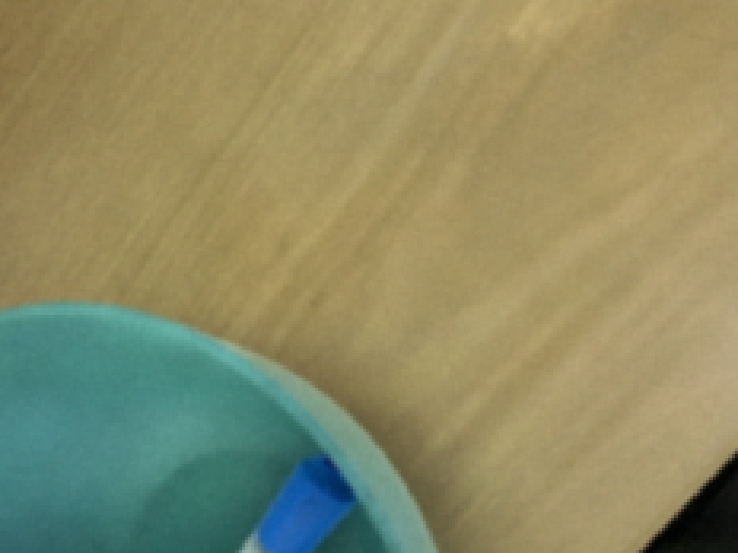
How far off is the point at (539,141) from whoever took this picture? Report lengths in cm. 16
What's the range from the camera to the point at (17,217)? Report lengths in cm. 23
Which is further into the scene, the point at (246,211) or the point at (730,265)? point at (246,211)
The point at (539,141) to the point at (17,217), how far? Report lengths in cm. 19
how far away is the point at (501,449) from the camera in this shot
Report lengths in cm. 15
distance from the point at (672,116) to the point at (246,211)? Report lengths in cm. 13
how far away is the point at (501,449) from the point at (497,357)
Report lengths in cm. 3
